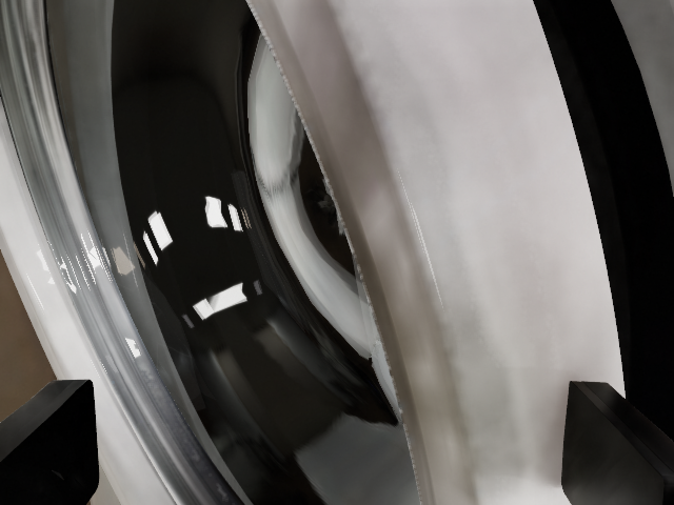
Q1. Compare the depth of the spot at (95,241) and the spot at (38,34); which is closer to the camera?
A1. the spot at (38,34)

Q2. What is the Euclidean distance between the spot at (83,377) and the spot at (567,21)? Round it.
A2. 42 cm

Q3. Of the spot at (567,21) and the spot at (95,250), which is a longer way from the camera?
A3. the spot at (95,250)

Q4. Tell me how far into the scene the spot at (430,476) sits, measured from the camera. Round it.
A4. 13 cm

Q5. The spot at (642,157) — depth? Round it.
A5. 18 cm

